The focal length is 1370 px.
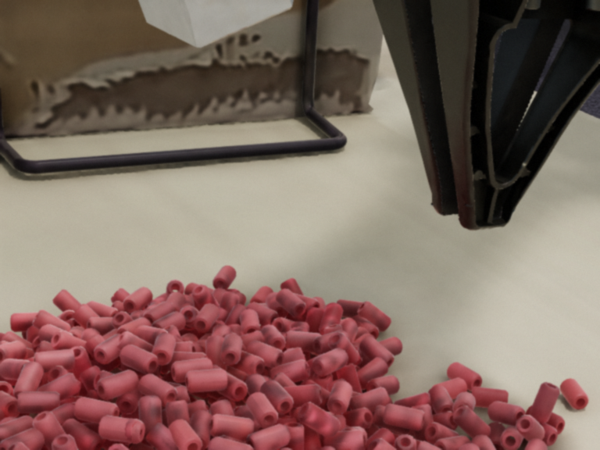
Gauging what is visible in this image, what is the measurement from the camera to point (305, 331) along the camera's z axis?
16.02 inches

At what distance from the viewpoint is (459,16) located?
1.084ft

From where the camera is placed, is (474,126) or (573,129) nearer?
(474,126)

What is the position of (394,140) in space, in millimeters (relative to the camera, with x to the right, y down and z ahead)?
(44, -39, 633)

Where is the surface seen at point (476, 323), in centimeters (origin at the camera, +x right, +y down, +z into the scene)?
(5.8, 3.2, 45.0)

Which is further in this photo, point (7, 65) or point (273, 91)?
point (273, 91)

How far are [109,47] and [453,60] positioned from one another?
294 mm

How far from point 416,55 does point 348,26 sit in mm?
296

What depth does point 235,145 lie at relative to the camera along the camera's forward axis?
0.590m

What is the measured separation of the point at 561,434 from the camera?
38.3 cm

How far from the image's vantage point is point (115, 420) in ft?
1.096

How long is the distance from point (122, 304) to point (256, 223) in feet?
0.351

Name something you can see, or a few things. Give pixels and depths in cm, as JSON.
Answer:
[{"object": "red cylinder", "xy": [273, 360], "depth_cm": 38.3}]

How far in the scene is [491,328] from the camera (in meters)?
0.446

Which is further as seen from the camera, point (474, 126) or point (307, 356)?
point (307, 356)

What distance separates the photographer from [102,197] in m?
0.541

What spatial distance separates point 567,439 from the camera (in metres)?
0.381

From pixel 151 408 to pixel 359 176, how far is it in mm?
255
